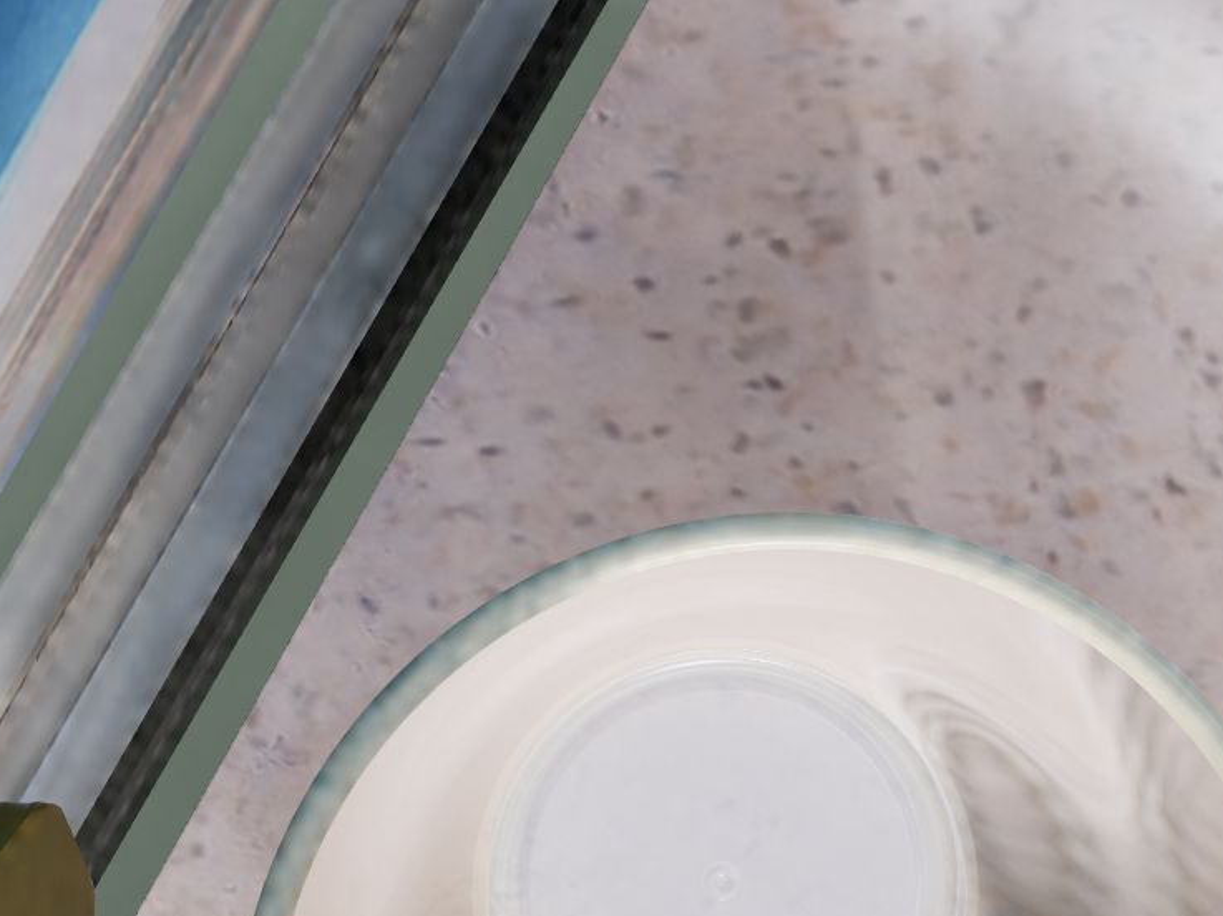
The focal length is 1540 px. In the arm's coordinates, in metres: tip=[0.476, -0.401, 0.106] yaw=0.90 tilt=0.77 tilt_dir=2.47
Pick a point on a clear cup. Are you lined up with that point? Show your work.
Clear cup: pixel (606, 910)
Spot straight below the gripper: (707, 770)
Error right in the picture ≈ -0.012 m
Error up in the picture ≈ -0.016 m
Picture right, in the arm's axes = (cos(yaw), sin(yaw)) = (cos(0.90), sin(0.90)) = (0.622, 0.783)
Picture up, in the arm's axes = (-sin(yaw), cos(yaw)) = (-0.783, 0.622)
Move = error right × picture right + error up × picture up = -0.012 × (0.622, 0.783) + (-0.016) × (-0.783, 0.622) = (0.005, -0.019) m
Target = tip + move = (0.476, -0.401) + (0.005, -0.019) = (0.481, -0.420) m
Distance to move = √(0.005² + (-0.019)²) = 0.01965 m
Lined up (within 0.02 m)? 0.01965 < 0.02, so yes
